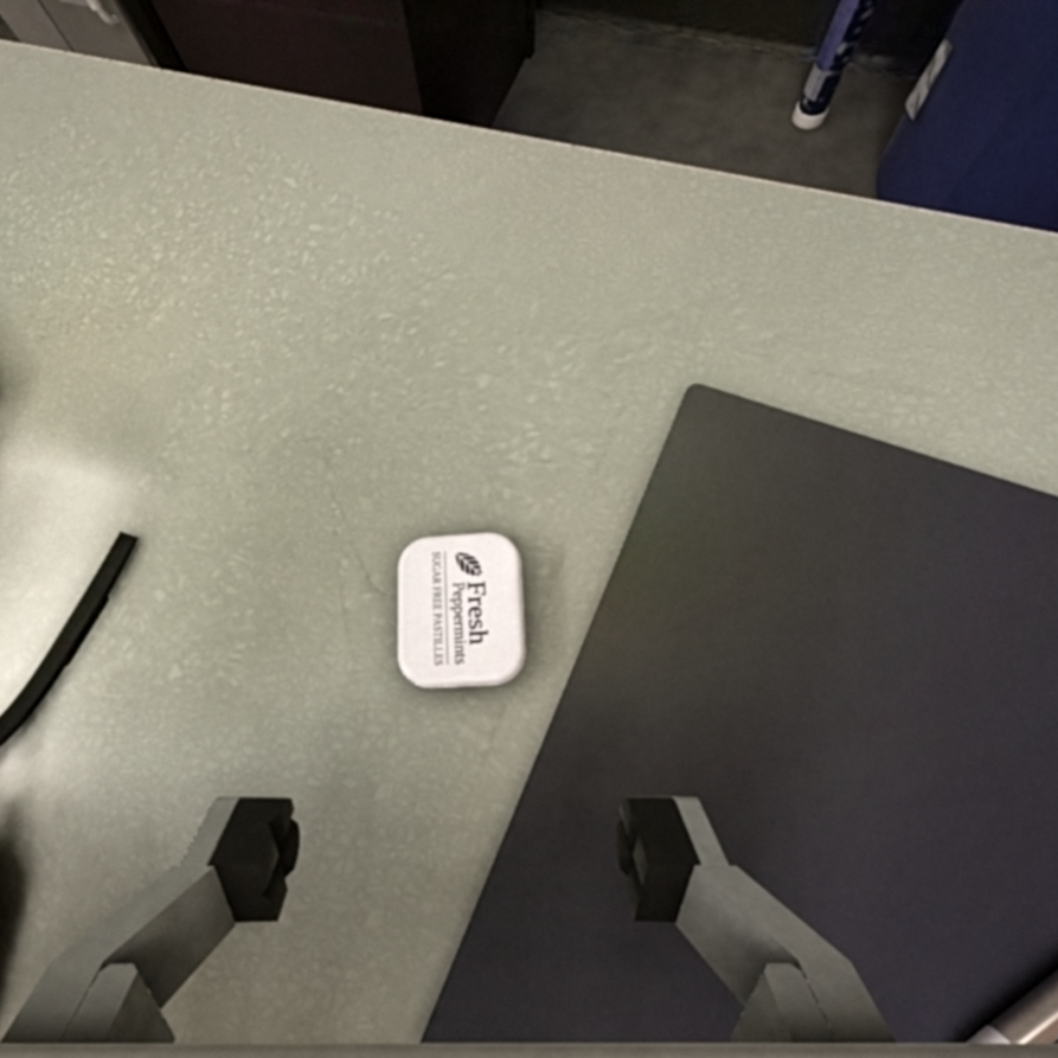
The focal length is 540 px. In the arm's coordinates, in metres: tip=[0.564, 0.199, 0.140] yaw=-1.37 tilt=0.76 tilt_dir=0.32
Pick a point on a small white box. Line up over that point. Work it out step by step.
Small white box: at (465, 610)
Going straight down, the gripper lands at: (492, 778)
Gap right in the picture ≈ -0.010 m
Gap up in the picture ≈ 0.063 m
Picture right, in the arm's axes = (cos(yaw), sin(yaw)) = (cos(-1.37), sin(-1.37)) = (0.199, -0.980)
Picture up, in the arm's axes = (-sin(yaw), cos(yaw)) = (0.980, 0.199)
Move = gap right × picture right + gap up × picture up = -0.010 × (0.199, -0.980) + 0.063 × (0.980, 0.199) = (0.060, 0.022) m
Target = tip + move = (0.564, 0.199) + (0.060, 0.022) = (0.624, 0.221) m
Distance to move = √(0.060² + 0.022²) = 0.064 m
Lined up before the move (within 0.02 m)? 0.064 ≥ 0.02, so no
